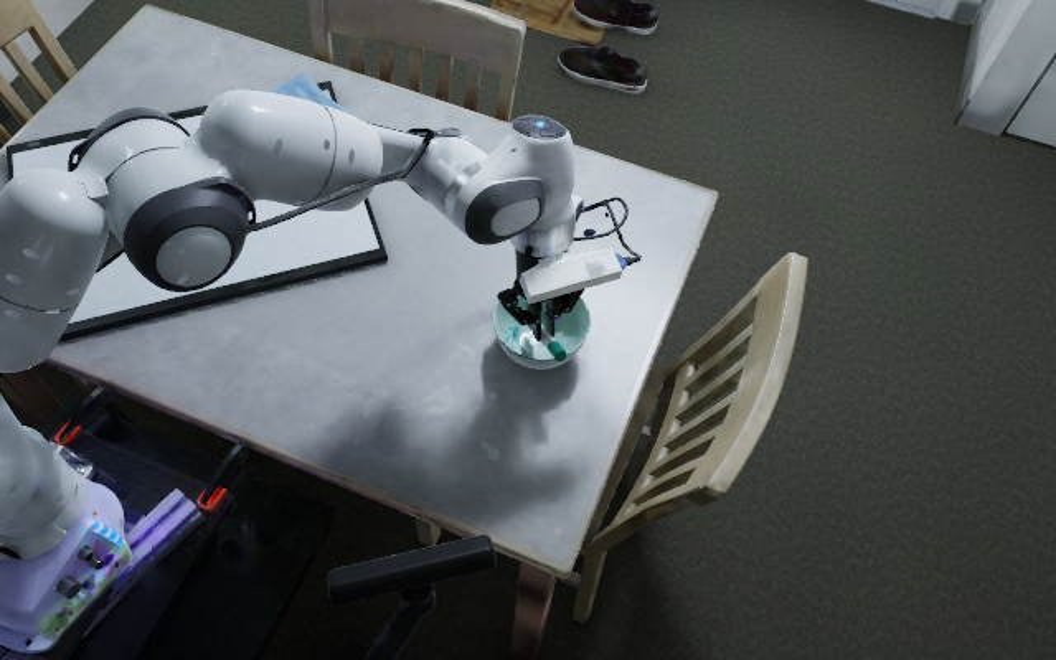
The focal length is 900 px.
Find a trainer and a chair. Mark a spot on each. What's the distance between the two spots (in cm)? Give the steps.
Trainer: pixel (604, 58), depth ≈ 276.8 cm
Chair: pixel (758, 405), depth ≈ 124.7 cm
Difference in the image plane ≈ 93.8 cm
Depth difference = 276.8 - 124.7 = 152.1 cm
Total distance = √(difference in the image plane² + depth difference²) = √(93.8² + 152.1²) = 178.7 cm
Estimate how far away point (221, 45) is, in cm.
177.6
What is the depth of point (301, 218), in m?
1.539
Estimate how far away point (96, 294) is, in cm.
144.1
